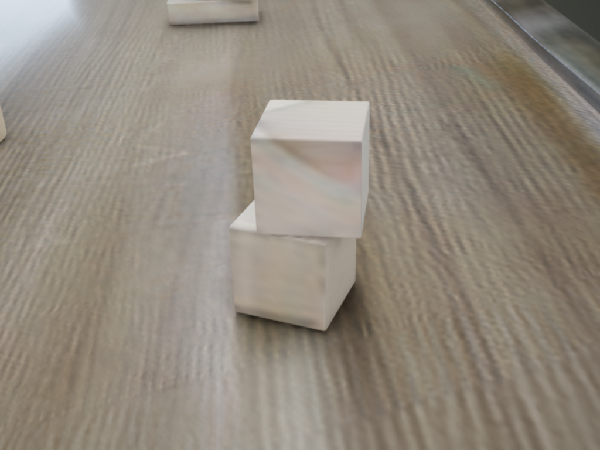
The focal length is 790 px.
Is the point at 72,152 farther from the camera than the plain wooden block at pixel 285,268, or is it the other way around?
The point at 72,152

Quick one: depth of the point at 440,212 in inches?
About 11.7 inches

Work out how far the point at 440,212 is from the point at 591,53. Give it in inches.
About 7.5 inches

